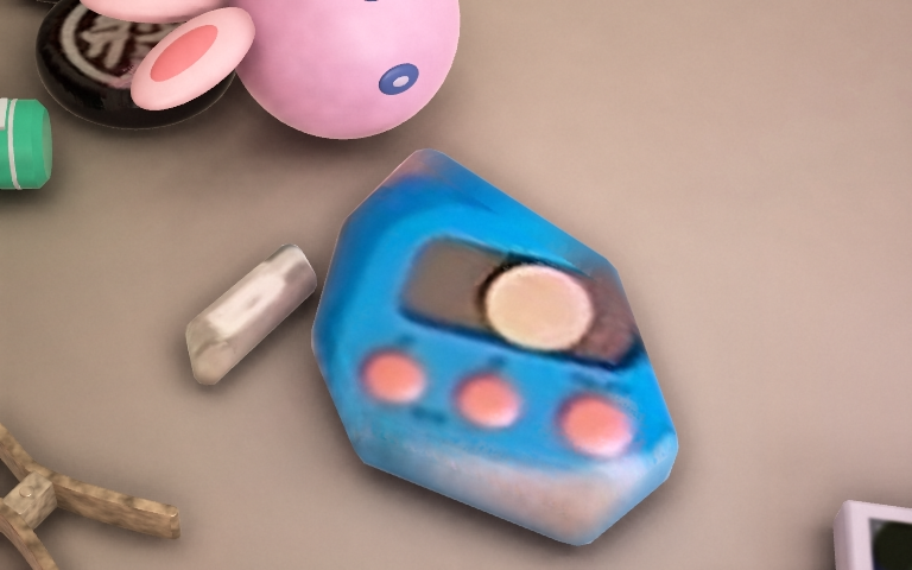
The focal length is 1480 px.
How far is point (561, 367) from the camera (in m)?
0.28
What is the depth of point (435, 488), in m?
0.27
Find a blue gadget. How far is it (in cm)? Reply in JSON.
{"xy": [519, 404], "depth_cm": 26.8}
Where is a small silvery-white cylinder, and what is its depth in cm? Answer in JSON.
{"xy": [236, 325], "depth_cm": 28.7}
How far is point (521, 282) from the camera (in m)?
0.29
